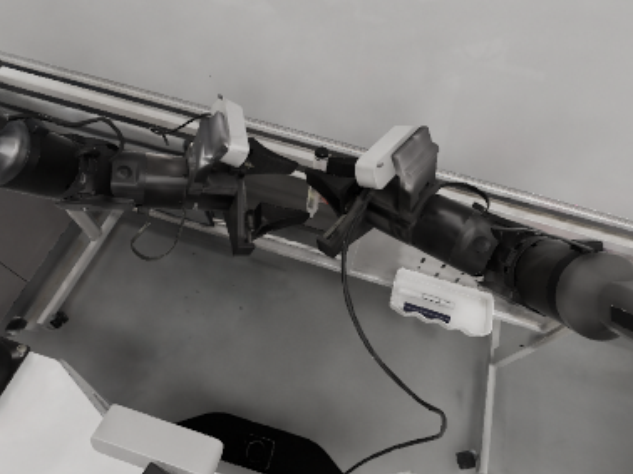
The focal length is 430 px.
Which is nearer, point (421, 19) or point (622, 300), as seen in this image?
point (622, 300)

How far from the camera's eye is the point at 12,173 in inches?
12.68

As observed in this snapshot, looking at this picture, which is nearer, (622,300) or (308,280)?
(622,300)

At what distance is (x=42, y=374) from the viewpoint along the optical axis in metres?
0.536

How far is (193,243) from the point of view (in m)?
1.386

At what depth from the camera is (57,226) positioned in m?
1.263

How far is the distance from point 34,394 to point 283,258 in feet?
2.927

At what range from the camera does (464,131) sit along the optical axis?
0.509 meters

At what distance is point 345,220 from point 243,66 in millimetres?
260

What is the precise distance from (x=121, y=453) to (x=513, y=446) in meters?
1.183

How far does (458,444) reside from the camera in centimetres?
117.8

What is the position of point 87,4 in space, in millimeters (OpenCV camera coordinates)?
(-283, -290, 505)

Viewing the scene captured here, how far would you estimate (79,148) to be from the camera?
1.233 ft

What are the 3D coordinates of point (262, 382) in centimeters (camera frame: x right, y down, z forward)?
(-14.7, 38.7, 121.6)

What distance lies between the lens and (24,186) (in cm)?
34.1

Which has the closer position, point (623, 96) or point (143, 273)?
point (623, 96)

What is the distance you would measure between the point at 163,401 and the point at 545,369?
106.7cm

